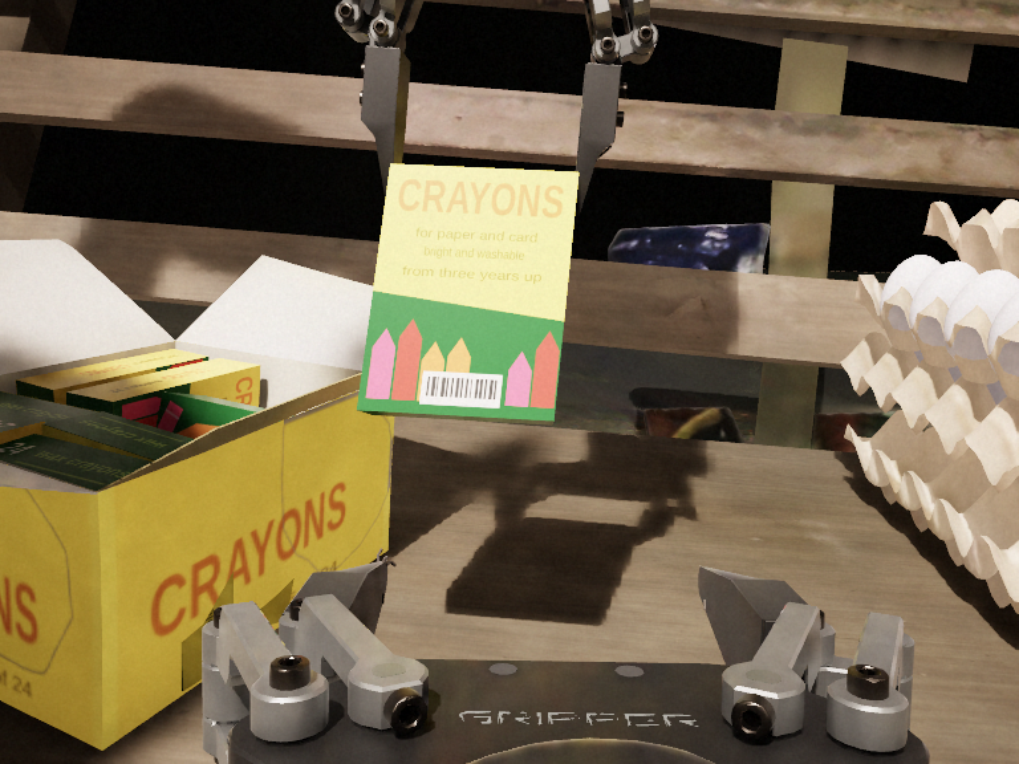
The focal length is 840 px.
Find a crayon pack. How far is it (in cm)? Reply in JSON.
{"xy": [463, 275], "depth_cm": 29.6}
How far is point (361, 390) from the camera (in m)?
0.291
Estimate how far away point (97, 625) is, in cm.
27.7
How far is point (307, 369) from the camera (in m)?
0.448
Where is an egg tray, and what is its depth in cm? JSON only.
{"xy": [977, 320], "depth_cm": 42.0}
